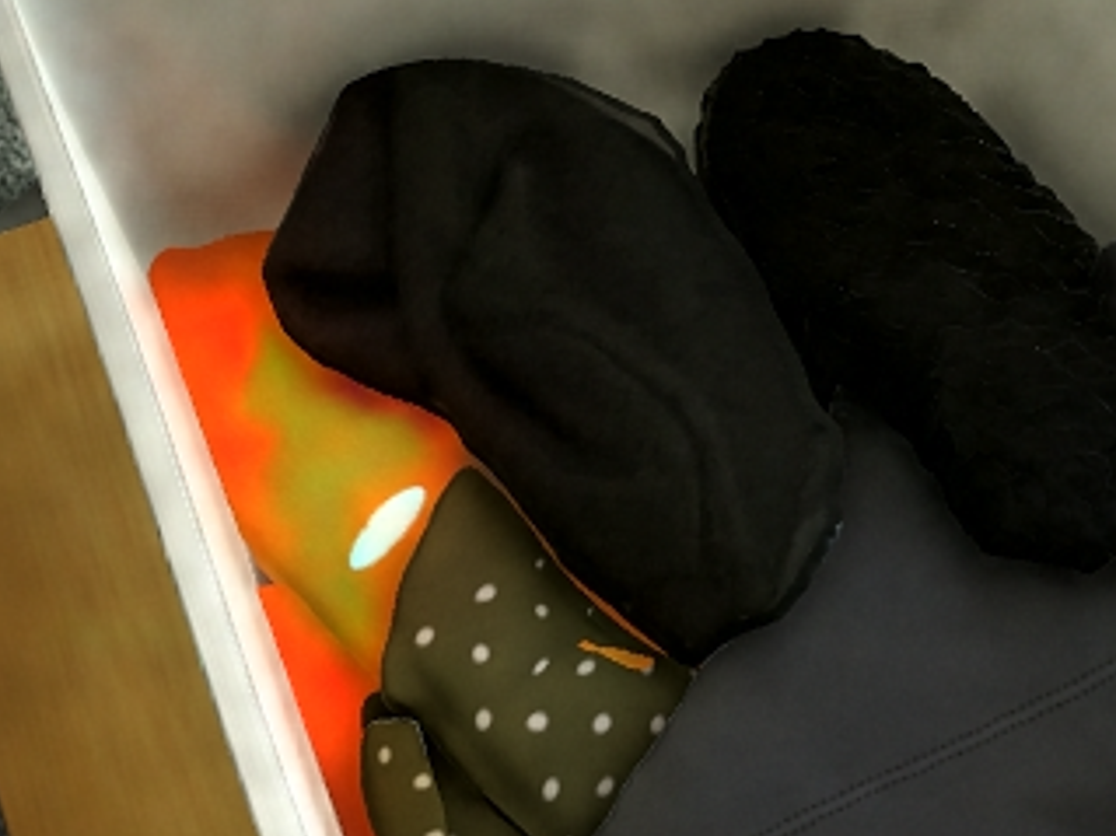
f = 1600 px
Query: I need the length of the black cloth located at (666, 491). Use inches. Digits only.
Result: 6.8
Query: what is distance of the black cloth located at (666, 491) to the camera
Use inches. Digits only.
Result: 14.7
